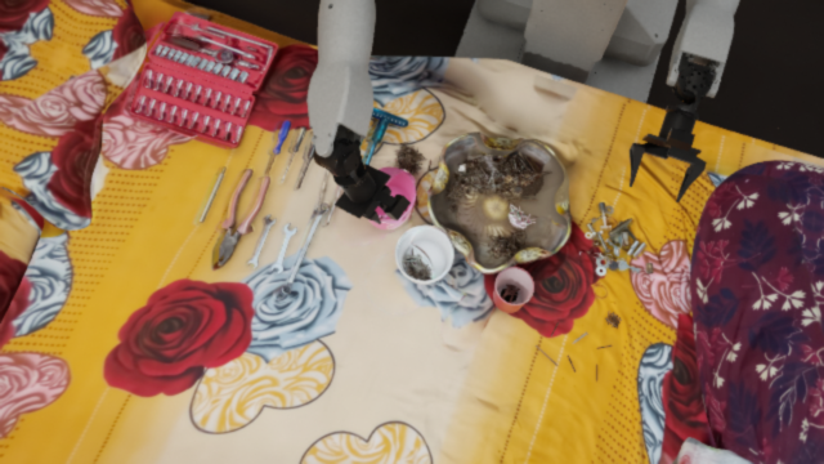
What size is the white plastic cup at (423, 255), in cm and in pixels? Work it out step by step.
Physical size ≈ 11.7 cm
Opposite edges: (395, 255), (454, 255)
Apparent size = 454 - 395 = 59 px
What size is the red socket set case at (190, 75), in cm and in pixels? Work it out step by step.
Physical size ≈ 23.8 cm
Opposite edges: (149, 62), (254, 97)
Apparent size = √((254 - 149)² + (97 - 62)²) = 111 px
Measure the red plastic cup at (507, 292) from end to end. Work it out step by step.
Physical size ≈ 9.4 cm
Opposite edges: (495, 305), (527, 273)
Apparent size = √((527 - 495)² + (305 - 273)²) = 45 px
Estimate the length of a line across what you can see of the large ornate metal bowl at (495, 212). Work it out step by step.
Physical size ≈ 29.6 cm
Opposite edges: (427, 208), (568, 194)
Apparent size = √((568 - 427)² + (208 - 194)²) = 142 px
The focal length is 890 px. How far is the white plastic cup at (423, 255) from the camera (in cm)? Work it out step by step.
Depth = focal length · physical size / apparent size = 890 · 11.7 / 59 = 176.5 cm
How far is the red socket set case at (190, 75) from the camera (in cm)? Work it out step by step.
Depth = focal length · physical size / apparent size = 890 · 23.8 / 111 = 190.8 cm
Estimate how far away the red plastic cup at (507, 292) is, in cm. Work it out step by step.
Depth = focal length · physical size / apparent size = 890 · 9.4 / 45 = 185.9 cm
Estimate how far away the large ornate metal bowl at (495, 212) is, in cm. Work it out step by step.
Depth = focal length · physical size / apparent size = 890 · 29.6 / 142 = 185.5 cm
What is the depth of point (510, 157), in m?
1.89
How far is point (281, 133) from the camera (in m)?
1.87
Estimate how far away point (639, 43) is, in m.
2.19
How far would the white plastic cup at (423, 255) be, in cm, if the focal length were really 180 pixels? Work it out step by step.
Depth = focal length · physical size / apparent size = 180 · 11.7 / 59 = 35.7 cm
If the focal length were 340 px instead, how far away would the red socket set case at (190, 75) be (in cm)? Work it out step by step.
Depth = focal length · physical size / apparent size = 340 · 23.8 / 111 = 72.9 cm
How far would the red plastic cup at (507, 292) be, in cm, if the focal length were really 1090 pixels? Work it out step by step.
Depth = focal length · physical size / apparent size = 1090 · 9.4 / 45 = 227.7 cm
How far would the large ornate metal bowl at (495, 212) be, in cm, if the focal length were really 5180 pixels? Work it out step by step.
Depth = focal length · physical size / apparent size = 5180 · 29.6 / 142 = 1079.8 cm
